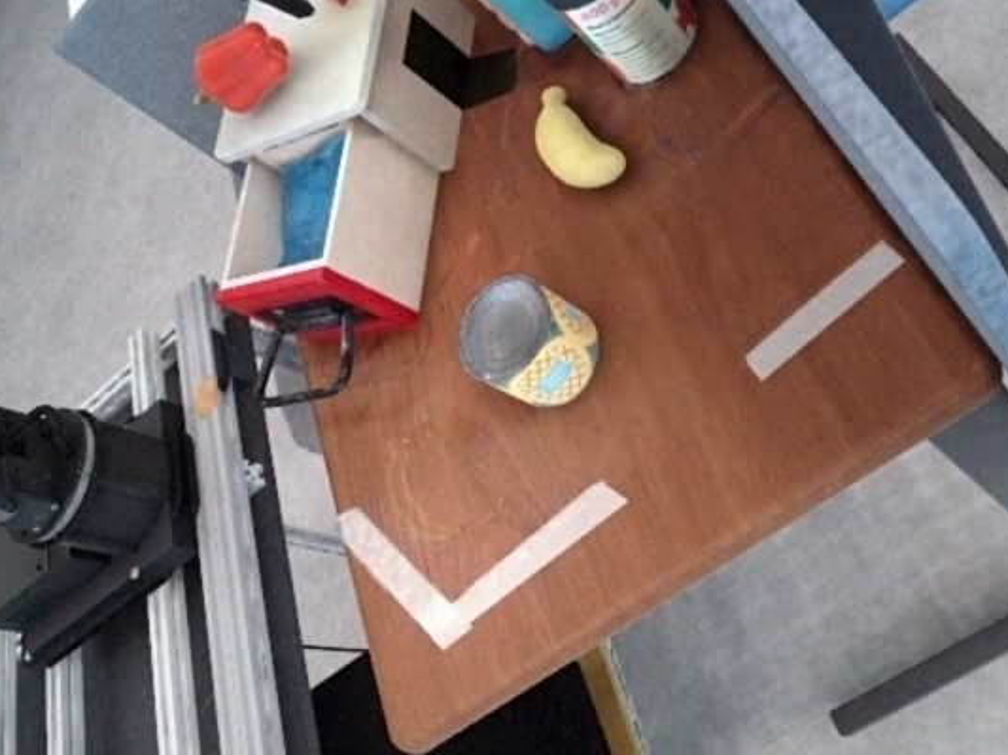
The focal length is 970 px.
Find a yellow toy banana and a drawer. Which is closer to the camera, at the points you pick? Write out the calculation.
Yellow toy banana: pixel (600, 165), depth ≈ 59.3 cm
Drawer: pixel (394, 245), depth ≈ 66.7 cm
Comparison: 59.3 < 66.7
Closer: yellow toy banana
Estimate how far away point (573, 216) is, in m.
0.624
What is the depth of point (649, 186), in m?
0.596
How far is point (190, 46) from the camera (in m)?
0.870
